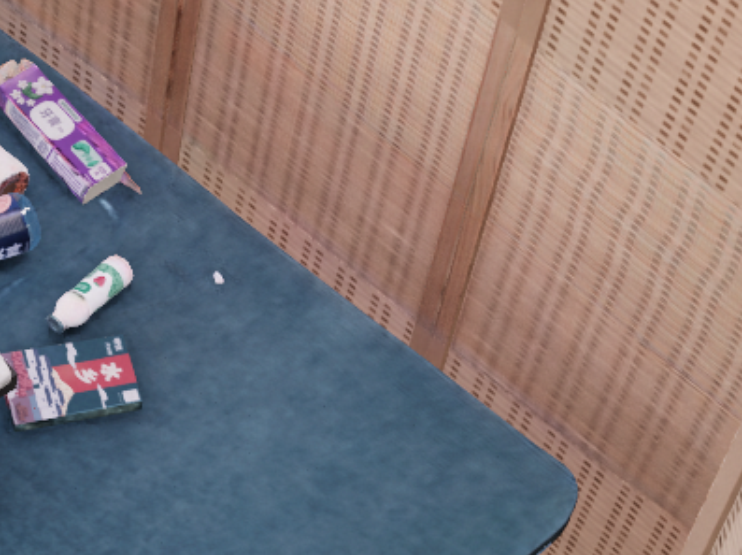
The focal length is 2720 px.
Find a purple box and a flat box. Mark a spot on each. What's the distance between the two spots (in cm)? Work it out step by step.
Purple box: pixel (90, 174), depth ≈ 318.5 cm
Flat box: pixel (38, 395), depth ≈ 302.8 cm
Gap in the image plane ≈ 27.2 cm
Depth gap = 318.5 - 302.8 = 15.7 cm
Straight-line distance = √(gap in the image plane² + depth gap²) = √(27.2² + 15.7²) = 31.4 cm
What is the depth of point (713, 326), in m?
3.215
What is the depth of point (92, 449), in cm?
301.5
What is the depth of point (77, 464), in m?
3.002
